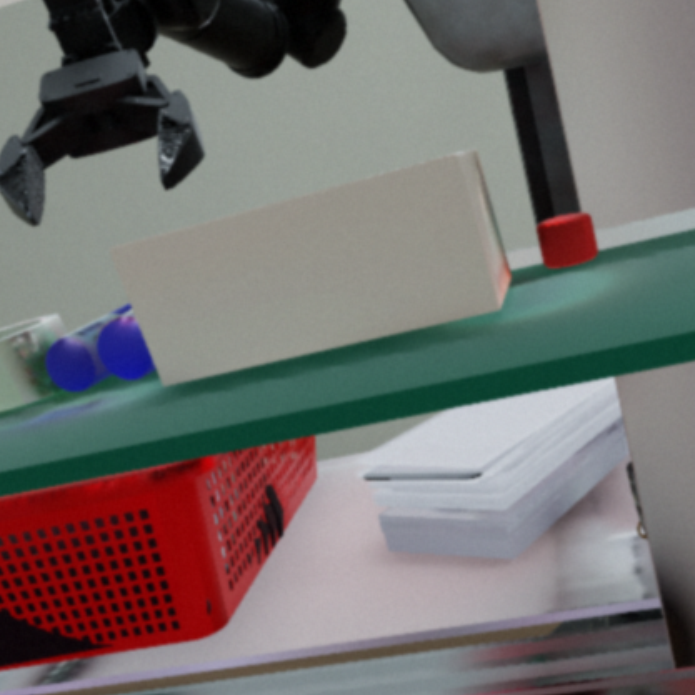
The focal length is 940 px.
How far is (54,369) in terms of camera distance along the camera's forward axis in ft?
0.993

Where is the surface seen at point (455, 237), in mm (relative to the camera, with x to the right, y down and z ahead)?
(28, -28, 242)

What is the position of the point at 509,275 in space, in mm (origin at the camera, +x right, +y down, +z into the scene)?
(49, -22, 286)

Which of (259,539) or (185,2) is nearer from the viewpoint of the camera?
(259,539)

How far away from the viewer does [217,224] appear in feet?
0.828

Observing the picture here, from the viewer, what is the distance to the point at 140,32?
0.851 metres

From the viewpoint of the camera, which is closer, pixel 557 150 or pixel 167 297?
pixel 167 297

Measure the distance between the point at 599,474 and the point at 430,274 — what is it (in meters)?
0.337

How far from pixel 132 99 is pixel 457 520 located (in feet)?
1.424

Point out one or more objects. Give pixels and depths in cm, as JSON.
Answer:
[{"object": "beige box", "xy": [207, 332], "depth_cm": 26.3}, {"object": "red cap", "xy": [564, 237], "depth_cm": 29.4}, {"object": "red basket", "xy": [180, 547], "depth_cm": 45.1}]

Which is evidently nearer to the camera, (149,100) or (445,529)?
(445,529)

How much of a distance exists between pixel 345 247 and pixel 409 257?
17 millimetres

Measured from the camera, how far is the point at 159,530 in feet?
1.470

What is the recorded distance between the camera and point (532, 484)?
1.633 feet

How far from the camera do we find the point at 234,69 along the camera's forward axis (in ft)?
3.475

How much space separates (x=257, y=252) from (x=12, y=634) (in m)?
0.325

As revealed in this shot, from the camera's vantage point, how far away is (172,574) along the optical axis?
0.457m

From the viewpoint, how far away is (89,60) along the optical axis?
75.7cm
